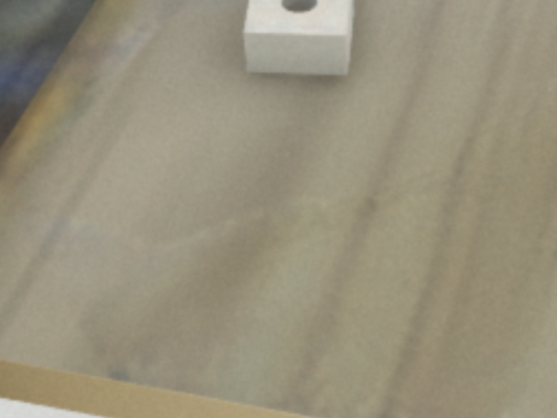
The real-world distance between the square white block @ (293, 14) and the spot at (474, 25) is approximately 57 mm.
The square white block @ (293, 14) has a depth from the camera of 516 mm.
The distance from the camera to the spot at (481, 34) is 531 mm.
